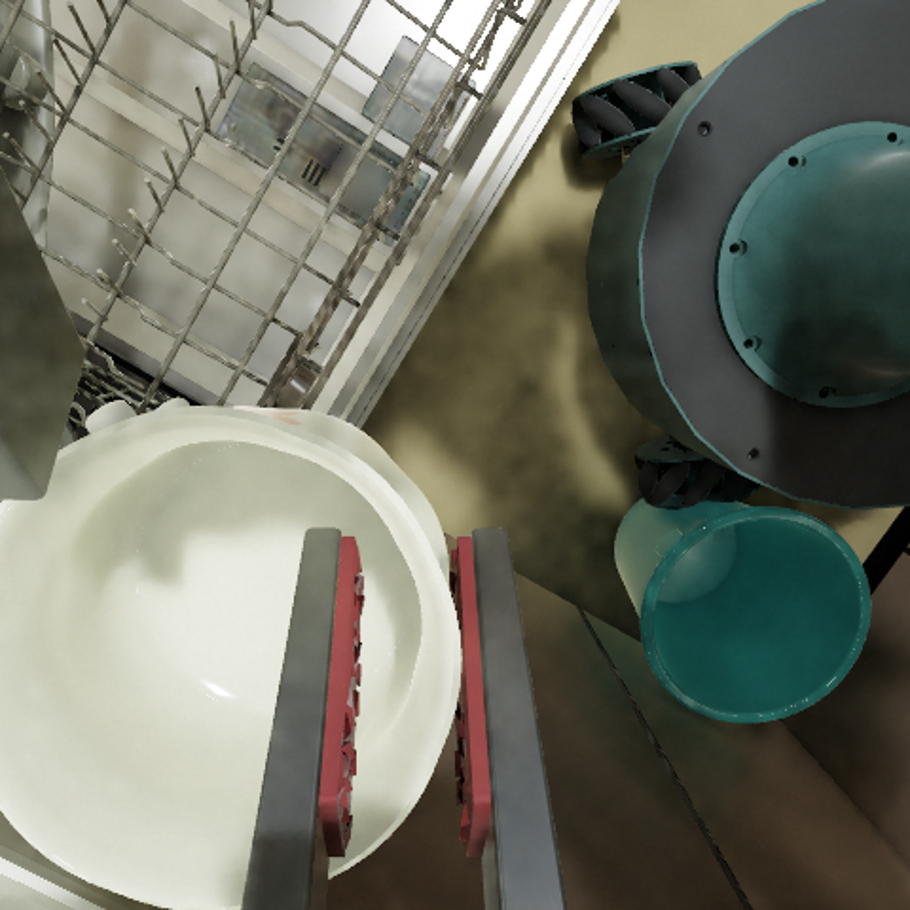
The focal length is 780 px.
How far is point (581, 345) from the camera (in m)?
0.978
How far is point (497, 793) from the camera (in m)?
0.087
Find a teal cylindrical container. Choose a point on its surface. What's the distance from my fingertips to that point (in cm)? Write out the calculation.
Where the fingertips would meet: at (406, 568), depth ≈ 12.1 cm
Teal cylindrical container: at (728, 634), depth ≈ 95.1 cm
Ahead = object depth − fingertip depth = 95.1 − 12.1 = 83.0 cm
Right of the fingertips ≈ 39.0 cm
Down from the fingertips ≈ 20.2 cm
Distance = √(ahead² + right² + down²) = √(83.0² + 39.0² + 20.2²) = 93.9 cm
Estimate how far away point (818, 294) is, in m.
0.610
